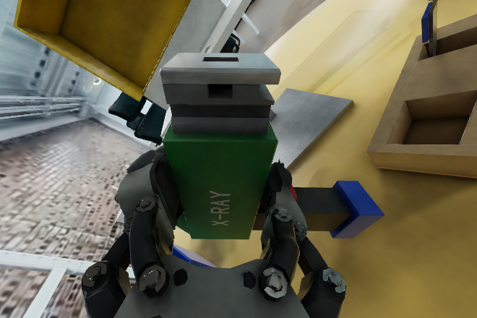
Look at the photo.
The analyser is approximately 6 cm in width.
The longest visible dimension of the analyser is 15 cm.
Relative to the camera, the tweezers seen at (432, 9) sits at a depth of 14 cm.
The segment joining the analyser seen at (218, 141) and the tweezers seen at (432, 9) has a length of 23 cm.
The range from the camera to the blue rectangular block is 15 cm.
